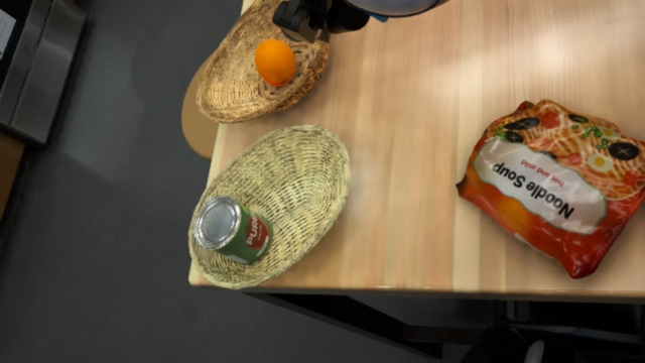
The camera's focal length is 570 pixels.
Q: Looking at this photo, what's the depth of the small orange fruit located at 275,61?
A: 30.3 in.
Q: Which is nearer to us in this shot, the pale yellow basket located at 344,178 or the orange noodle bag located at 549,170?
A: The orange noodle bag.
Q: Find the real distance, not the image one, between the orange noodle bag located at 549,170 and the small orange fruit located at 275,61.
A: 15.3 in.
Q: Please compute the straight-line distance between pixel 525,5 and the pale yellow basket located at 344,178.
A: 11.8 in.
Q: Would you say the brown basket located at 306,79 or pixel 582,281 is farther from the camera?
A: The brown basket located at 306,79.
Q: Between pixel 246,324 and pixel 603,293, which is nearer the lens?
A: Pixel 603,293.
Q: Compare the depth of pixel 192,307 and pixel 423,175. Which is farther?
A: Pixel 192,307.
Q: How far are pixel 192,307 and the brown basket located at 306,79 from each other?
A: 58.0 in.
